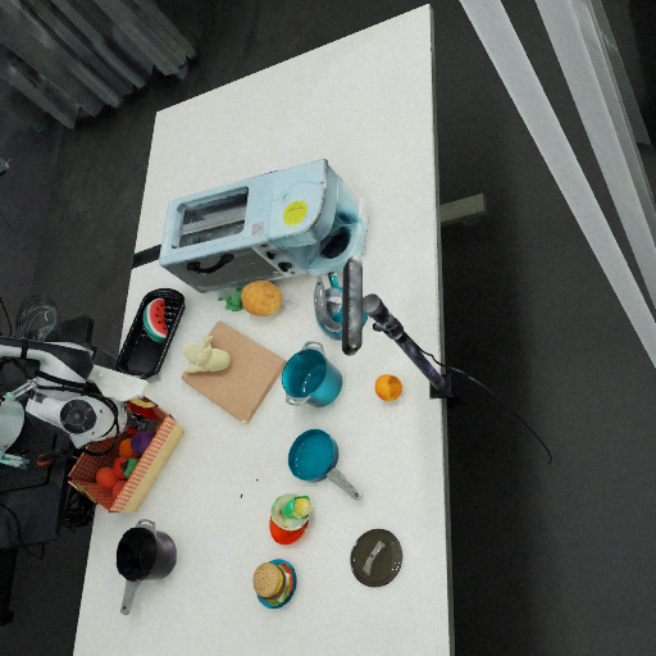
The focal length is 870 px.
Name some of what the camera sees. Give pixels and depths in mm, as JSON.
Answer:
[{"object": "dark brown pot lid", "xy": [381, 546], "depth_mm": 1685}, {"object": "black rectangular pan", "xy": [140, 363], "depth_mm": 2255}, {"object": "teal kettle", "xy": [331, 324], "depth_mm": 1897}, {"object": "light blue toaster oven", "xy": [320, 221], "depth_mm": 1893}, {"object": "brown cutting board", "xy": [232, 391], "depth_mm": 2040}, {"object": "teal frying pan", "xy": [320, 461], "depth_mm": 1852}]

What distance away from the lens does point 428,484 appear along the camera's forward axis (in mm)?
1708

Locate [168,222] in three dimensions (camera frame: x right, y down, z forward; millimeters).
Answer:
(-387, -257, 2110)

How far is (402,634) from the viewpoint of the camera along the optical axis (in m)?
1.607

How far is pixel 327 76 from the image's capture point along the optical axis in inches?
93.03

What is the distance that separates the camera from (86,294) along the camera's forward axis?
12.227ft

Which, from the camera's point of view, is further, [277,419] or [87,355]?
[277,419]

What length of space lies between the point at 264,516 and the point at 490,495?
0.834 metres

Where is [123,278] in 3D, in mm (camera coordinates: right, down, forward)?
(-857, -207, 3646)

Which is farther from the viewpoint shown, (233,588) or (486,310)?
(486,310)

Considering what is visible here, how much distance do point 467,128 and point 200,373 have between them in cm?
147.5

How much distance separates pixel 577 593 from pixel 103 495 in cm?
121.4

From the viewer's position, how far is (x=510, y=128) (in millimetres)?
2957

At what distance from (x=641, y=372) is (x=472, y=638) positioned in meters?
0.852

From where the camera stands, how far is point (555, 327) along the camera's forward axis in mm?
2566

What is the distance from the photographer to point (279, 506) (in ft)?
5.966

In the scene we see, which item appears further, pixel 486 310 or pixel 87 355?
pixel 486 310

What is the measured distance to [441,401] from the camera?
177.1 centimetres
